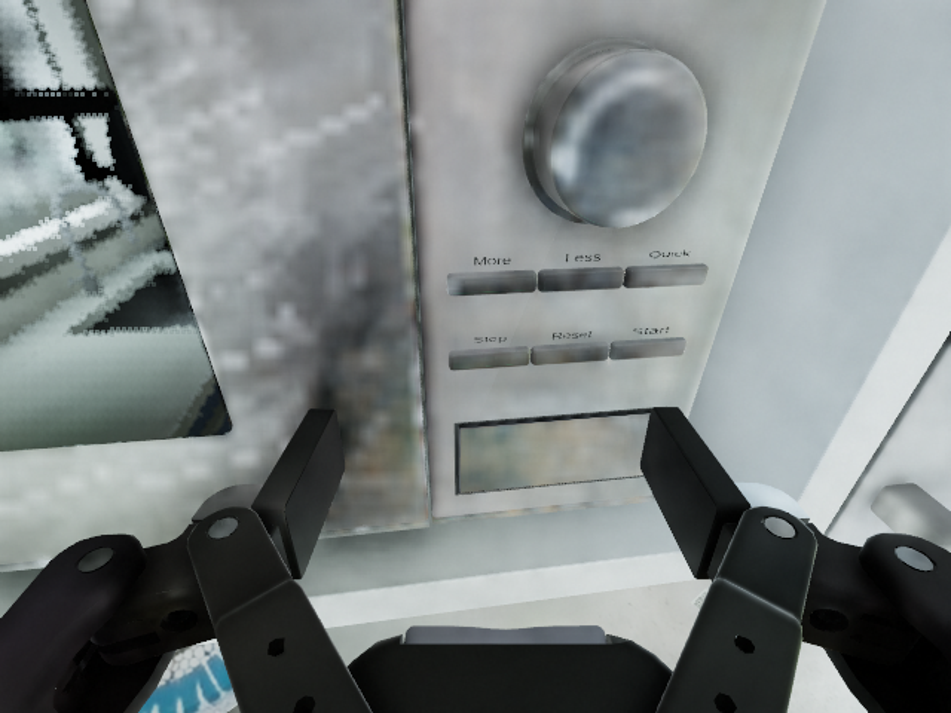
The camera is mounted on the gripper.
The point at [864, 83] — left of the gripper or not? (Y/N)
N
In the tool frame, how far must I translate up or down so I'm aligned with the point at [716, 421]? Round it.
Shift 4cm down.
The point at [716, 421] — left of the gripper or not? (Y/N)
N
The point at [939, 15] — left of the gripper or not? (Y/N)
N
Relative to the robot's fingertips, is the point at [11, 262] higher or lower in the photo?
In the photo, the point at [11, 262] appears higher than the robot's fingertips.
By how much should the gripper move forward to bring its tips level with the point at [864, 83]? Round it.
About 3cm, forward only.
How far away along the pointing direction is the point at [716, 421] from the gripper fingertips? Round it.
About 5cm.
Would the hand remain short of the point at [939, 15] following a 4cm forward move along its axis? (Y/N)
N
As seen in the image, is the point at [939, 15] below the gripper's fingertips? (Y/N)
N.
